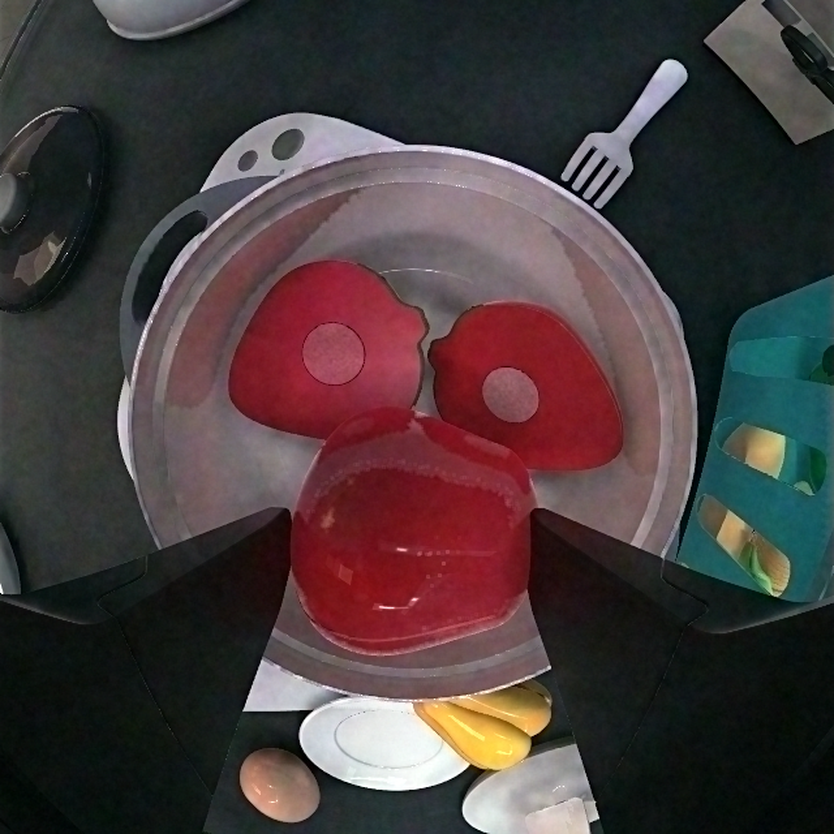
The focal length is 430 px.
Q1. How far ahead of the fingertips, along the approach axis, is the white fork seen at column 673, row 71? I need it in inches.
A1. 3.3 in

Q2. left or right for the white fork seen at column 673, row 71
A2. right

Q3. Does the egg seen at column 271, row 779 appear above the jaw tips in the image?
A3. no

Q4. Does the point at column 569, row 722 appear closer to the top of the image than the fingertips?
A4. no

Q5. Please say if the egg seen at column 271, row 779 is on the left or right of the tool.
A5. left

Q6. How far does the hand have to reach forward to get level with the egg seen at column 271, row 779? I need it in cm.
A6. 4.1 cm

